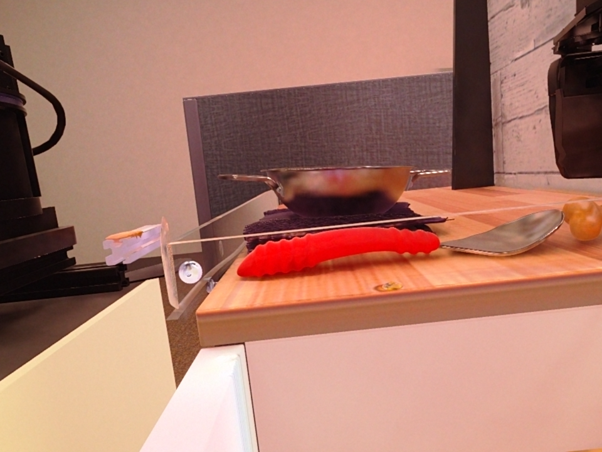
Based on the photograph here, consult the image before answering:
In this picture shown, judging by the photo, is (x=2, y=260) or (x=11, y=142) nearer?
(x=2, y=260)

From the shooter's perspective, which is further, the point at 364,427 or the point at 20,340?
the point at 20,340

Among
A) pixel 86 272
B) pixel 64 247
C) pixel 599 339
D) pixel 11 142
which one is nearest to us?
pixel 599 339

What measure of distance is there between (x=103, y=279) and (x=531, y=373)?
316mm

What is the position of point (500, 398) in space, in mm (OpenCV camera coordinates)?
(66, 57, 134)

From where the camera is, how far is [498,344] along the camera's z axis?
13.1 centimetres

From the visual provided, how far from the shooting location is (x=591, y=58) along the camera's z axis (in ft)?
0.56

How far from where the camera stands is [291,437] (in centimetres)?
13.7

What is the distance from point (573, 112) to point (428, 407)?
0.453 ft

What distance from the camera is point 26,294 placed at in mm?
340

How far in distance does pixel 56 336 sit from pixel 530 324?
256 millimetres

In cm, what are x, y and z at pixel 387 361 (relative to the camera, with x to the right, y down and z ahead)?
(2.8, 4.4, 13.3)

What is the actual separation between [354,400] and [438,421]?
0.03 meters

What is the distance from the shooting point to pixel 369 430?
136 millimetres

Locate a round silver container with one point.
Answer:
(319, 186)

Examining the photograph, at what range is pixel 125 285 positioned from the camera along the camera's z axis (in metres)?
0.35

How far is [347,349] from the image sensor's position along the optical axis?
0.13 metres

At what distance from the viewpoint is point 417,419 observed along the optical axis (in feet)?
0.45
